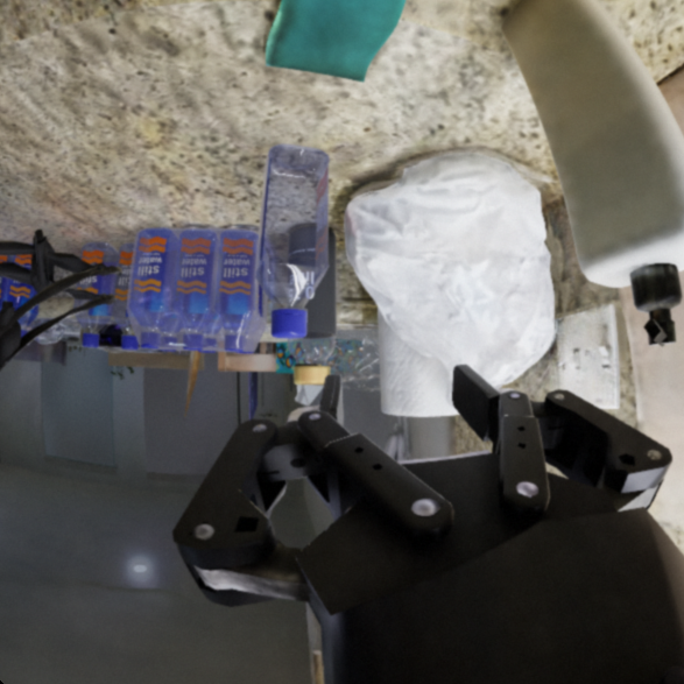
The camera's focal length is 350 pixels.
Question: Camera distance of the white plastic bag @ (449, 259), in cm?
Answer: 30.4 centimetres.

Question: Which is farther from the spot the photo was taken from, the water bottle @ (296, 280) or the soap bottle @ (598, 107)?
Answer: The water bottle.

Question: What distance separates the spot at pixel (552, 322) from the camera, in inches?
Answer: 14.1 inches.

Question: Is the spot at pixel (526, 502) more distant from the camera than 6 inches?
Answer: No.

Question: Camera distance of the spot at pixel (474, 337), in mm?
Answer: 346 millimetres.

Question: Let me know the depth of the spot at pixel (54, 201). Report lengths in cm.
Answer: 32.1 centimetres.

